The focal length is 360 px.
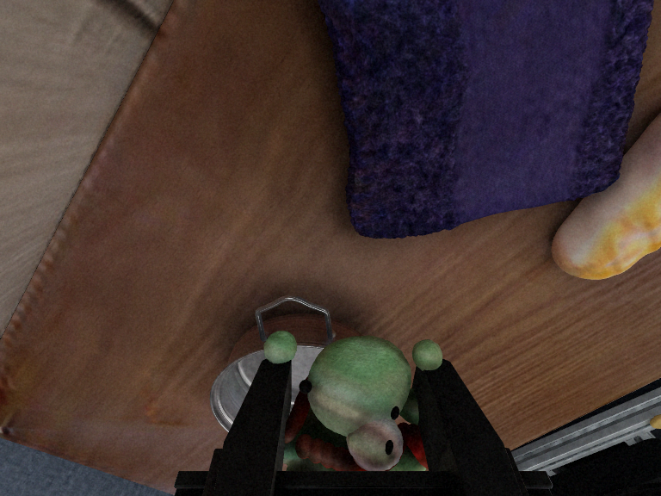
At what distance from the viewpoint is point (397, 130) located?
0.135 m

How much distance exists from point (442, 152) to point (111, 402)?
0.865 feet

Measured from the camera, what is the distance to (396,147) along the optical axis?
13.8 centimetres

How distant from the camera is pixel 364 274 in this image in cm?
18.9

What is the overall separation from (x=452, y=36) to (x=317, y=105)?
0.176 feet

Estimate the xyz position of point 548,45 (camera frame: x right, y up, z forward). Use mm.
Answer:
(72, 67, 119)

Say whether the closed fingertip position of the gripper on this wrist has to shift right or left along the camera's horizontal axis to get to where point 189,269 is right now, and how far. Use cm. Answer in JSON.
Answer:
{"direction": "left", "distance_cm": 8.1}

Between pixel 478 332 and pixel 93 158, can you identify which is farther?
pixel 478 332

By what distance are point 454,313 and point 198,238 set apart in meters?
0.144

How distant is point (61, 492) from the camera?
1.169 feet

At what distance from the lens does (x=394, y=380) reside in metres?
0.113

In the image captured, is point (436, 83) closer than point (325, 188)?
Yes

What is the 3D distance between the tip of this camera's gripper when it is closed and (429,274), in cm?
7.7

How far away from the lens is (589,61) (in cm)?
12.3

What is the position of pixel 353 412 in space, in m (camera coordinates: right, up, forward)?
(0.007, -0.048, 0.106)

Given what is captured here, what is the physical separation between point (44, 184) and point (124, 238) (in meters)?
0.050

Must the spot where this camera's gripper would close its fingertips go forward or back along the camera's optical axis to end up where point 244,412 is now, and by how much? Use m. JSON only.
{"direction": "back", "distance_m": 0.030}

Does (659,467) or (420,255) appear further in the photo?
(659,467)

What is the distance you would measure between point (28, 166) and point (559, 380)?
11.65 inches

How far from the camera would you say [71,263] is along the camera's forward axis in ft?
0.607

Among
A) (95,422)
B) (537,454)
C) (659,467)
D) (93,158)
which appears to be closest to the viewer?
(93,158)

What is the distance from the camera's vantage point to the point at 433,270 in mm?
188

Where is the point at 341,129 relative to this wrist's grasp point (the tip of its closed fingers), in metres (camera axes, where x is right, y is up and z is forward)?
(-0.004, 0.093, 0.015)

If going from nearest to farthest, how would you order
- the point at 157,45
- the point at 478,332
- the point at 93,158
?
1. the point at 157,45
2. the point at 93,158
3. the point at 478,332

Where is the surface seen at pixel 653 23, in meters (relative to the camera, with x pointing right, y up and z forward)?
(0.116, 0.080, 0.130)

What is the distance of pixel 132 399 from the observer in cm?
24.6

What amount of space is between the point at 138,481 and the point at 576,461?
16.96 inches
